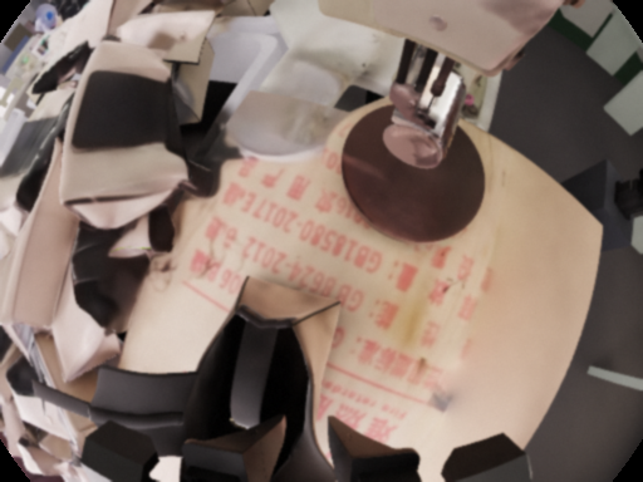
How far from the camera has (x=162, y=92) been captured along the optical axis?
28.7cm

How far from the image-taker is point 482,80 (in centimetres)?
34.1

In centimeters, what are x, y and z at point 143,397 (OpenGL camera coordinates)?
(-12.5, -11.0, -13.0)

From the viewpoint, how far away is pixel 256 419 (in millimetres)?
161

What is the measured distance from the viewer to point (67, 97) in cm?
26.2

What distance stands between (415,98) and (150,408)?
11.41 inches

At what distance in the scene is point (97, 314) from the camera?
22.3 centimetres

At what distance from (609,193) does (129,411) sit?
77.5 centimetres

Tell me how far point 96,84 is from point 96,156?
0.126m

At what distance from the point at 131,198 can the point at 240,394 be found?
0.256 metres

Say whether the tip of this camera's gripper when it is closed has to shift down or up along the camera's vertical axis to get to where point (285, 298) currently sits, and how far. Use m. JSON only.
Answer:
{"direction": "up", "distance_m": 0.056}

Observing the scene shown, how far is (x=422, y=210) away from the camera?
0.285 metres

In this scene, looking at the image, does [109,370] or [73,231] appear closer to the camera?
[109,370]

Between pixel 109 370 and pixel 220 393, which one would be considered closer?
pixel 109 370

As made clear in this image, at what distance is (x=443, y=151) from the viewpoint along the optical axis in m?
0.192

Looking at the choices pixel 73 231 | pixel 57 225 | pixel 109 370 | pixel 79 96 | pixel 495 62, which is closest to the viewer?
pixel 495 62

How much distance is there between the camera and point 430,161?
20.4cm

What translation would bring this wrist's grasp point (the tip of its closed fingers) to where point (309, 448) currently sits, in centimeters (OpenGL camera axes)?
(0.0, -5.8, -2.8)

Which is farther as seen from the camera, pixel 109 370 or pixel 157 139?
pixel 157 139

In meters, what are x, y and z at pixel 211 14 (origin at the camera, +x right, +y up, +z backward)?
(-0.205, 0.422, -0.323)

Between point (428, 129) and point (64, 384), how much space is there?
586mm

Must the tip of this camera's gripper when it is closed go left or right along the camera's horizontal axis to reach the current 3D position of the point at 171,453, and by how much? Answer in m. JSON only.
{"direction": "left", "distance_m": 0.122}

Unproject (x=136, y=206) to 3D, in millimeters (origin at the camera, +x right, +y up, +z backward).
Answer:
(-240, 45, -277)

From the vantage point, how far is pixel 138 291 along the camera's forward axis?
1.052 feet

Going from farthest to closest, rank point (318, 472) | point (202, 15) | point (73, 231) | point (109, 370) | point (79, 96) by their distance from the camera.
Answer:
point (202, 15)
point (73, 231)
point (79, 96)
point (318, 472)
point (109, 370)

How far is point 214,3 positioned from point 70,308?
25.28 inches

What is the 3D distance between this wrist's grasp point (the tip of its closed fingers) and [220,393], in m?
0.198
